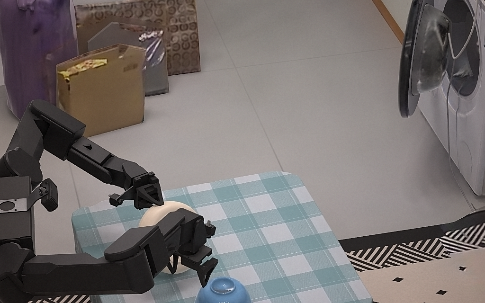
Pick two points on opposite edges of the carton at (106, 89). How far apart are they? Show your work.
Physical size ≈ 35.1 cm
Edge pixels: (56, 103), (145, 79)
Size in pixels = √((145 − 56)² + (103 − 79)²) = 92 px
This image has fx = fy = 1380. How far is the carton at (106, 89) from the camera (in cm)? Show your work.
Distance = focal length × physical size / size in pixels = 1380 × 35.1 / 92 = 526.5 cm
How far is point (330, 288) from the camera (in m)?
3.792
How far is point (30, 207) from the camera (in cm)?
342.3
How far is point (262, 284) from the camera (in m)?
3.806
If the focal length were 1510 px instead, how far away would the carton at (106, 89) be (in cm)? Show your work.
Distance = focal length × physical size / size in pixels = 1510 × 35.1 / 92 = 576.1 cm
